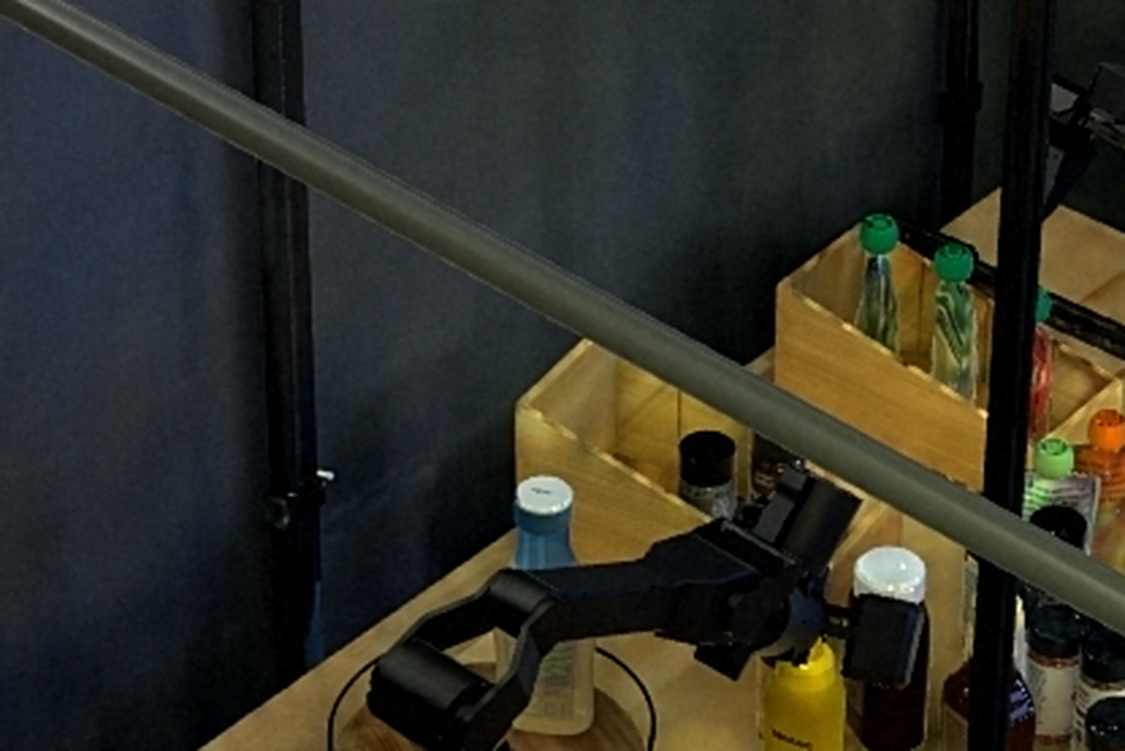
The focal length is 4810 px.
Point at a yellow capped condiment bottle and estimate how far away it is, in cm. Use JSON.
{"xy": [811, 725], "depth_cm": 345.5}
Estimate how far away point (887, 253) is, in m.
3.838
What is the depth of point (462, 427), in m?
4.031
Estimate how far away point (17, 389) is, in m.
3.495
